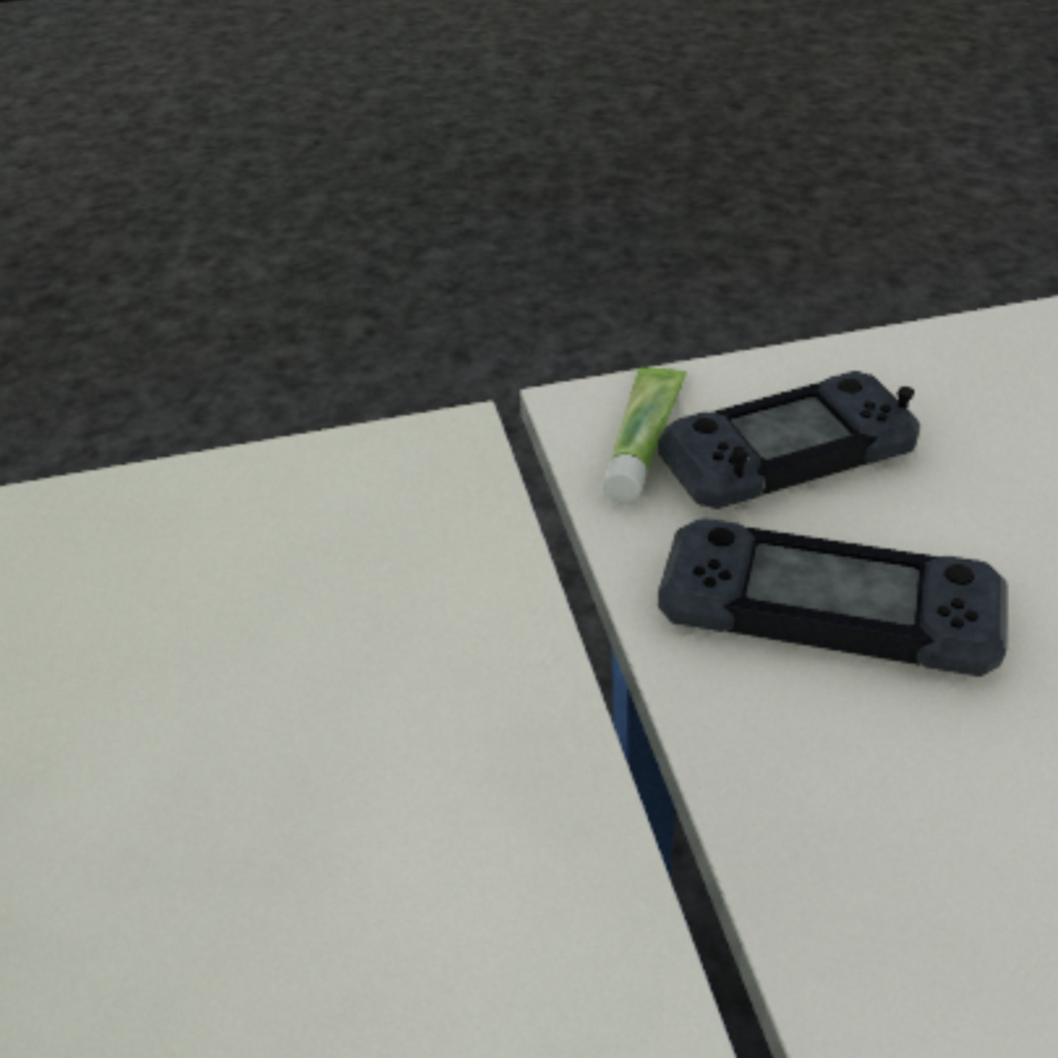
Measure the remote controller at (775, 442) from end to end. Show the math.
True span: about 17.7 cm
Opposite edges: (671, 471), (908, 406)
Span in the image = sqrt((908 - 671)^2 + (471 - 406)^2) = 246 px
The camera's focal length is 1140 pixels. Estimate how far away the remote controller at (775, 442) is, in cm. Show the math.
Distance = focal length * true span / span in the image = 1140 * 17.7 / 246 = 82.0 cm
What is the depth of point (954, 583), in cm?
68.7
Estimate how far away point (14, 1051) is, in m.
0.54
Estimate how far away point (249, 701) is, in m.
0.68
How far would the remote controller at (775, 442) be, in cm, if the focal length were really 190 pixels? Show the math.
Distance = focal length * true span / span in the image = 190 * 17.7 / 246 = 13.7 cm
